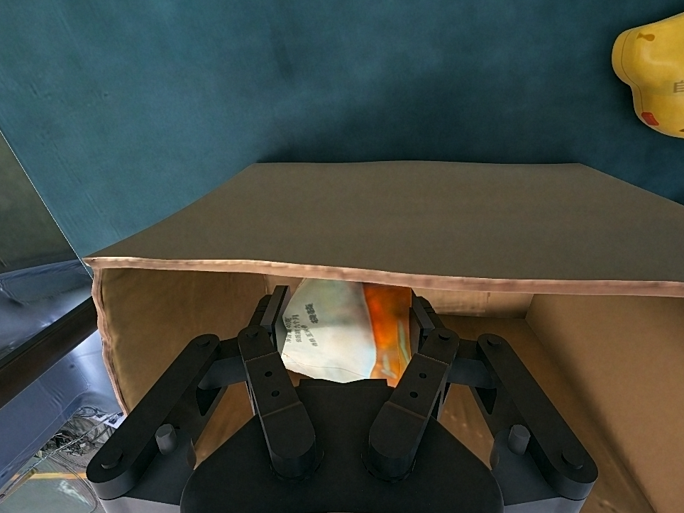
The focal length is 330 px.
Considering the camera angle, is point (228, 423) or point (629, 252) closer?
point (629, 252)

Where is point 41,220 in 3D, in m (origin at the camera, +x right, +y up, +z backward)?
(-1.032, 0.126, -1.154)

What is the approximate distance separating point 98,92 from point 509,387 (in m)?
0.303

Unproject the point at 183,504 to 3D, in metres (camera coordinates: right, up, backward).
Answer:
(-0.040, -0.062, -0.084)

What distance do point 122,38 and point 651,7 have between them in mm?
320

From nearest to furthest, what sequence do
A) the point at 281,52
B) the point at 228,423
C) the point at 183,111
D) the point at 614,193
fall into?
1. the point at 614,193
2. the point at 228,423
3. the point at 281,52
4. the point at 183,111

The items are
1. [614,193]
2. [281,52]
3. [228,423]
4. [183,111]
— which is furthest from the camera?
[183,111]

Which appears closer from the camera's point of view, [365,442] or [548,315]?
[365,442]

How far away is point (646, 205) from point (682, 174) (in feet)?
0.391

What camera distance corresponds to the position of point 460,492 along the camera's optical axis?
0.083 metres

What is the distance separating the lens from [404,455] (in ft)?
0.273

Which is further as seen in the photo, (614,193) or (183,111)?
(183,111)

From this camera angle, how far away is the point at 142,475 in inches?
3.70

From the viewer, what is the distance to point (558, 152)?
22.1 cm

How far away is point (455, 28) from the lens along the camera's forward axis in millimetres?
197

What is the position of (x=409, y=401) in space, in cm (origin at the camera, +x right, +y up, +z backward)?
(2.1, -4.4, -10.1)

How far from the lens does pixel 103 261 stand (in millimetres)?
96

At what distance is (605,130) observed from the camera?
8.36 inches

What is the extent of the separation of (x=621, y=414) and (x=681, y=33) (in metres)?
0.197

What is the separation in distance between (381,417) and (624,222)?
0.411 feet

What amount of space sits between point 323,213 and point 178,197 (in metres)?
0.164

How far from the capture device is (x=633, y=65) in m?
0.176

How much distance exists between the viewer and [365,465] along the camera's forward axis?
0.089m
